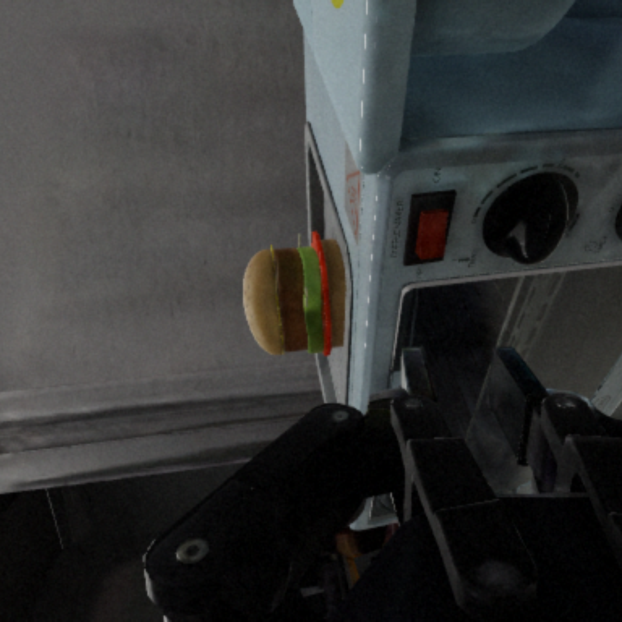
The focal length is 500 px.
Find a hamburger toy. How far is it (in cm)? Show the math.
Pixel: (295, 313)
Opposite edges: (294, 248), (294, 351)
Span in pixels = 351 - 248 = 103 px
Physical span ≈ 6.4 cm
Depth = focal length · physical span / span in pixels = 500 · 6.4 / 103 = 31.1 cm
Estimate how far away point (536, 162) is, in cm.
16.8
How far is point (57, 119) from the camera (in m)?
1.015
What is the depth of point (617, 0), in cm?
24.8
